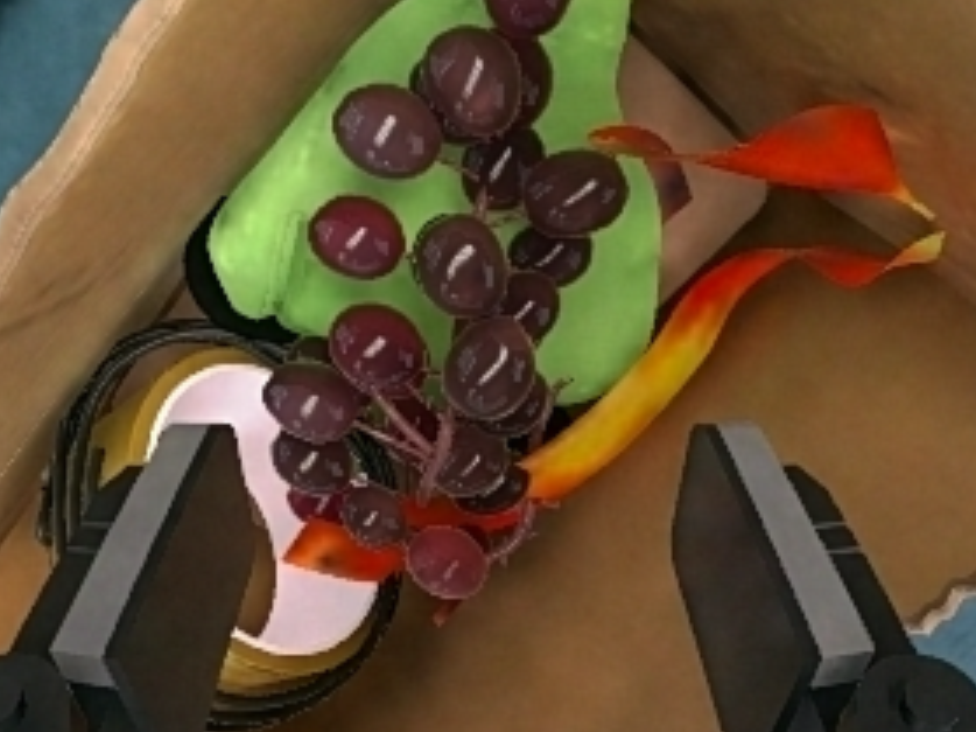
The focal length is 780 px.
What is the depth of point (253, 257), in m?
0.175
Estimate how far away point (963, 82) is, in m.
0.082
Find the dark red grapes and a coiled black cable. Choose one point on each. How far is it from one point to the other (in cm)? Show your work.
Dark red grapes: at (330, 383), depth ~ 17.4 cm
Coiled black cable: at (124, 355), depth ~ 19.1 cm
Difference across the image ~ 5.9 cm
Depth difference = 19.1 - 17.4 = 1.7 cm
Distance = sqrt(difference across the image**2 + depth difference**2) = sqrt(5.9**2 + 1.7**2) = 6.1 cm
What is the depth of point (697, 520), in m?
0.085
